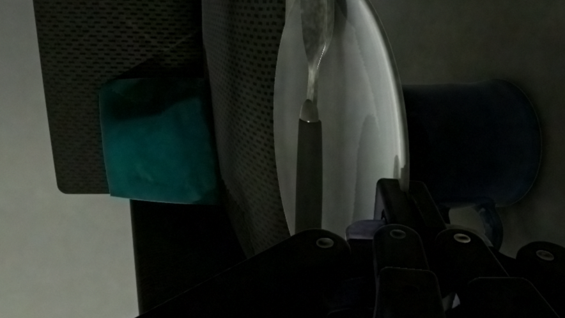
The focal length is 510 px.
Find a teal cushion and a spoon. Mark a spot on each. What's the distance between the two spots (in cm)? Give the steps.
Teal cushion: pixel (165, 166), depth ≈ 96.4 cm
Spoon: pixel (314, 45), depth ≈ 21.1 cm
Difference in the image plane ≈ 29.1 cm
Depth difference = 96.4 − 21.1 = 75.3 cm
Straight-line distance = √(difference in the image plane² + depth difference²) = √(29.1² + 75.3²) = 80.7 cm
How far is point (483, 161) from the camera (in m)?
0.215
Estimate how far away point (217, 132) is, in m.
0.939
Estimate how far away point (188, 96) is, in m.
0.971
